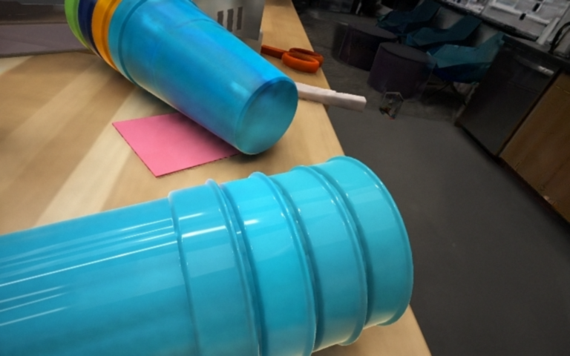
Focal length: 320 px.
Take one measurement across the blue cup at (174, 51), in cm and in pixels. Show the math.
True span ≈ 16.6 cm
Opposite edges: (117, 6), (282, 135)
Span in the image = sqrt((282 - 117)^2 + (135 - 6)^2) = 209 px
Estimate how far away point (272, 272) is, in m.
0.10
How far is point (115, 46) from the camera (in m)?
0.26
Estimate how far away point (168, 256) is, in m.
0.09
